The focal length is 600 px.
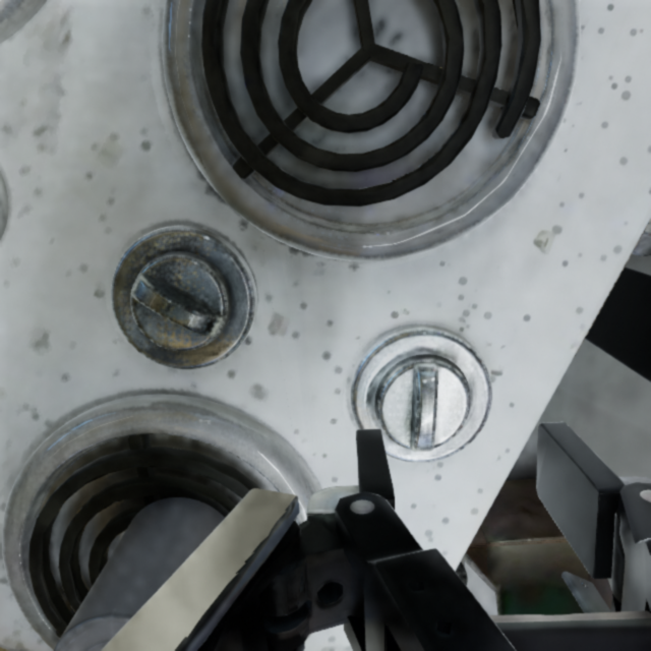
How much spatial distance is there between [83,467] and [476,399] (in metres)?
0.149

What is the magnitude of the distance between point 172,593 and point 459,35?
170 mm

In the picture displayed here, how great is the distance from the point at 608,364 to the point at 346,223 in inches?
28.03

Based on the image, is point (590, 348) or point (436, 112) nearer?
point (436, 112)

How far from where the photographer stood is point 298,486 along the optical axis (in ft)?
0.747

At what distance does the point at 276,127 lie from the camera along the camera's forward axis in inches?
7.48

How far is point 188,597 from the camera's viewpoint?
88 millimetres

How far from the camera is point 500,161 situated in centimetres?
20.0

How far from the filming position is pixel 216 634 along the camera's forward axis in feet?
0.297

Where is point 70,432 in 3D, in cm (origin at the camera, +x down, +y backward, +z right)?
(4.0, -22.5, -9.5)

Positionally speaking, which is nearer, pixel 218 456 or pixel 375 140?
pixel 375 140

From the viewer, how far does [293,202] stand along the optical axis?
0.206 metres

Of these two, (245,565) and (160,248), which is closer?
(245,565)

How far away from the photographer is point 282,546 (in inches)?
4.30

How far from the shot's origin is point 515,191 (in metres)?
0.201

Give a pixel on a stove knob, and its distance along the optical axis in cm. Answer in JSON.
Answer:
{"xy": [421, 407], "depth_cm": 20.9}

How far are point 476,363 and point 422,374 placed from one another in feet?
0.077

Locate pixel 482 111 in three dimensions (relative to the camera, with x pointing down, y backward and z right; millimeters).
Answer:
(-67, -187, 49)
